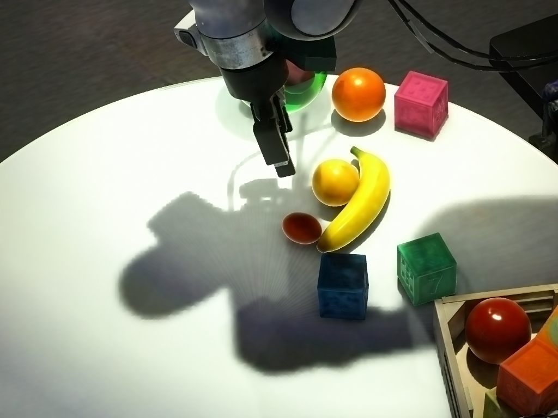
**Question:** How far is the green block seen at (x=437, y=275) from the pink block seen at (x=425, y=97) (meters)? Leave out the unit.
**Answer:** 0.3

**Question:** Find the depth of the round yellow fruit seen at (x=332, y=178). In meters, please. Leave out the unit.
**Answer:** 1.7

**Question:** Based on this photo, what's the distance between the yellow banana seen at (x=334, y=239) and the red round toy seen at (x=499, y=337) (meters)? Leave out the unit.
**Answer:** 0.3

**Question:** How far into the scene is the yellow banana seen at (x=334, y=239), counting from the camera (meters)? Leave out the unit.
**Answer:** 1.7

**Question:** In the actual world, the round yellow fruit seen at (x=332, y=178) is how far from the spot at pixel (x=470, y=140) (meters)? Leave out the unit.
**Answer:** 0.2

